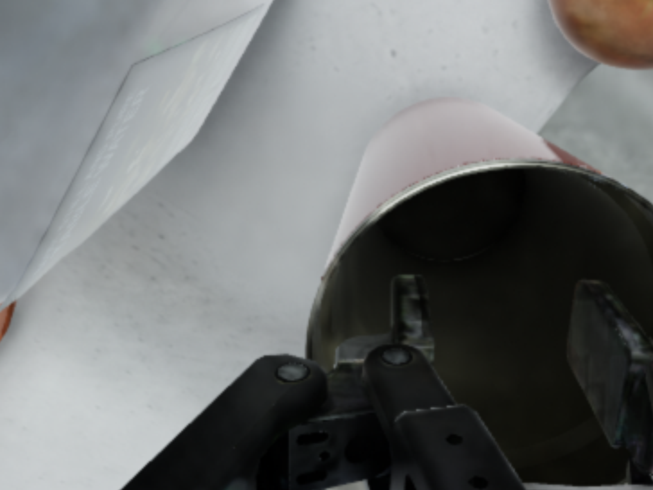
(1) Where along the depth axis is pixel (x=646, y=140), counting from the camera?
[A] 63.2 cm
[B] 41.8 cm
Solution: [B]
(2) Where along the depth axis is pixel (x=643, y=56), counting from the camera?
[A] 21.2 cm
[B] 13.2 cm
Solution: [A]
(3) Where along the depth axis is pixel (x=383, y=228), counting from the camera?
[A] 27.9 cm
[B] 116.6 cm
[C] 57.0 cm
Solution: [A]
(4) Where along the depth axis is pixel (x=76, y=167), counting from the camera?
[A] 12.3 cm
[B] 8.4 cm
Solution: [A]
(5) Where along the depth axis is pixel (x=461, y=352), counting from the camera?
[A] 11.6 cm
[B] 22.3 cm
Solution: [B]
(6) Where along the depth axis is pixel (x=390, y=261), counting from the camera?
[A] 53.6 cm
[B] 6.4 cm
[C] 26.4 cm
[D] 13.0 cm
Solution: [C]
